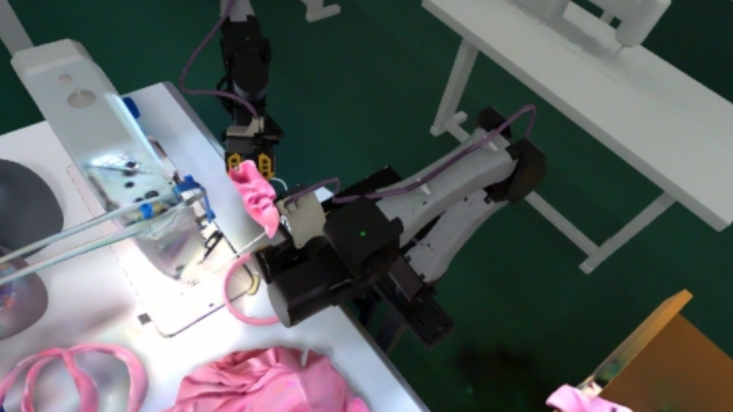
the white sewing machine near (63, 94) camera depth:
75.1 centimetres
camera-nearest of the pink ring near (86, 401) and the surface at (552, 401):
The pink ring near (86, 401)
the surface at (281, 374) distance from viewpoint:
67.0 centimetres
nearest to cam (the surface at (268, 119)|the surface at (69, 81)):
The surface at (69, 81)
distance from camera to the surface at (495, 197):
58.4 centimetres
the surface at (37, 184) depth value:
81.2 centimetres
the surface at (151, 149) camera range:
71.6 centimetres
